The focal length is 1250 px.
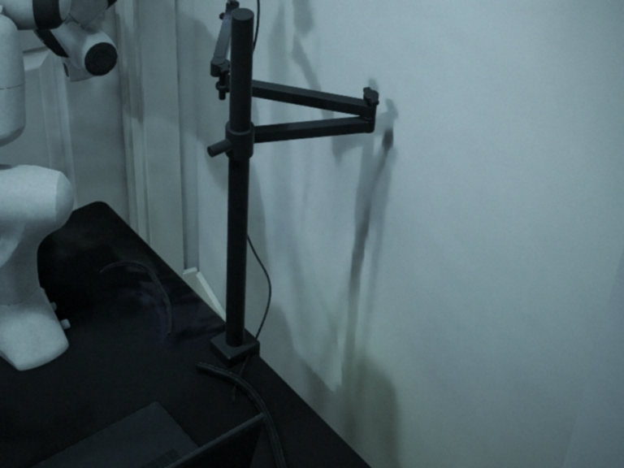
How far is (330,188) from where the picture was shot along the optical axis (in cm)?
226.8

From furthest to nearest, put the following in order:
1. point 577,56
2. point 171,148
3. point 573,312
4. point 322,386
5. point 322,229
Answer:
point 171,148 → point 322,386 → point 322,229 → point 573,312 → point 577,56

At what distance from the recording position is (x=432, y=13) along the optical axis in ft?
5.771

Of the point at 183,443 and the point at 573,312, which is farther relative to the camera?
the point at 183,443

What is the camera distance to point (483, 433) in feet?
6.431

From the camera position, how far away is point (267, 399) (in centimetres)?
212.4

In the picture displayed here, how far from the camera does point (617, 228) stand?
1491 millimetres

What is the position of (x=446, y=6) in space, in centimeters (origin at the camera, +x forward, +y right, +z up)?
(171.9, 18.4, 31.2)

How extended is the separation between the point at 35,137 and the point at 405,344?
44.62 inches

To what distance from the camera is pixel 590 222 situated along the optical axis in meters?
1.538

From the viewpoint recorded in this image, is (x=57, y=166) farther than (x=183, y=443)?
Yes

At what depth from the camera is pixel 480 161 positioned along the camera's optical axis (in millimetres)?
1745

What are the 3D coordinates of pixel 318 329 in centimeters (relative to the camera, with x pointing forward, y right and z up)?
(251.7, 1.4, -19.2)

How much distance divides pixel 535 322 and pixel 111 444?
2.373ft

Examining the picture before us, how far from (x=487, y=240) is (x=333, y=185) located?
0.518m

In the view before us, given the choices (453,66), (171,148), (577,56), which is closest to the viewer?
(577,56)

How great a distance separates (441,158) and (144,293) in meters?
0.708

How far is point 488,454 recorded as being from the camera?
1964 millimetres

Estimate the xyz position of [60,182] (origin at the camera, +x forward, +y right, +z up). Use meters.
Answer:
(2.020, -0.405, 0.083)

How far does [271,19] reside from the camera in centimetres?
231.2

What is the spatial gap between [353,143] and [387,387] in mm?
458

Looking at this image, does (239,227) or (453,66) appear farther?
(239,227)

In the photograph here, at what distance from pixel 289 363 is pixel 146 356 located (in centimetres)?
61.2
